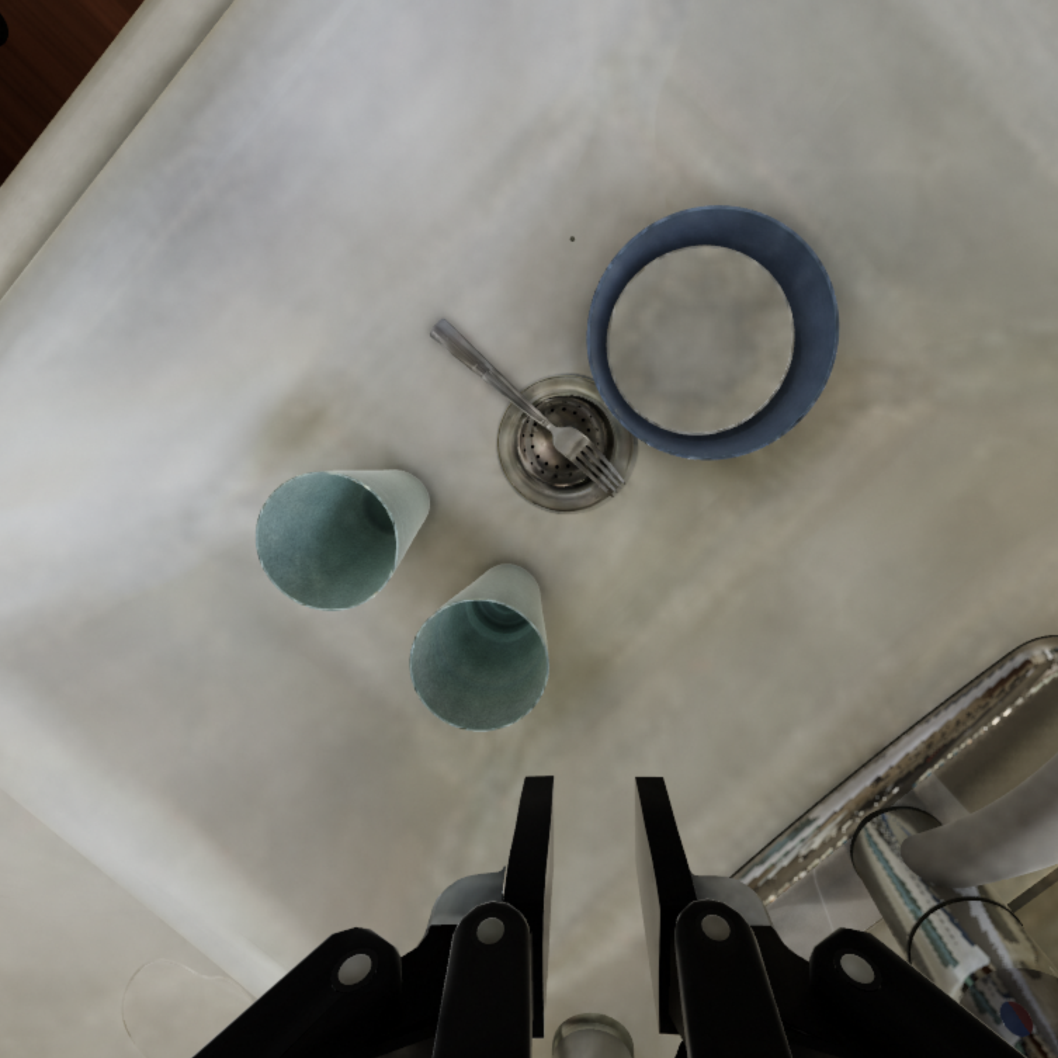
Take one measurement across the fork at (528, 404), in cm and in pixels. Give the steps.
Actual size ≈ 20.1 cm
Edge pixels: (437, 323), (620, 486)
Size in the image = √((620 - 437)² + (486 - 323)²) = 245 px
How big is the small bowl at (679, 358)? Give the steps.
Actual size ≈ 13.6 cm
Edge pixels: (632, 408), (768, 271)
Size in the image = √((768 - 632)² + (408 - 271)²) = 193 px
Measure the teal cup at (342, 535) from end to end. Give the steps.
Actual size ≈ 8.9 cm
Edge pixels: (341, 470), (344, 609)
Size in the image = √((344 - 341)² + (609 - 470)²) = 139 px
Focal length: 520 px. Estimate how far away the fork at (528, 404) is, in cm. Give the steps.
Distance from the camera = focal length × actual size / size in the image = 520 × 20.1 / 245 = 42.7 cm
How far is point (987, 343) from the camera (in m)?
0.33
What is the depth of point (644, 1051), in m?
0.29
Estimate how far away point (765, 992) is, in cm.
6.9
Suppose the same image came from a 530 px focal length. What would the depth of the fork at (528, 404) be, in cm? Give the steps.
Distance from the camera = focal length × actual size / size in the image = 530 × 20.1 / 245 = 43.5 cm
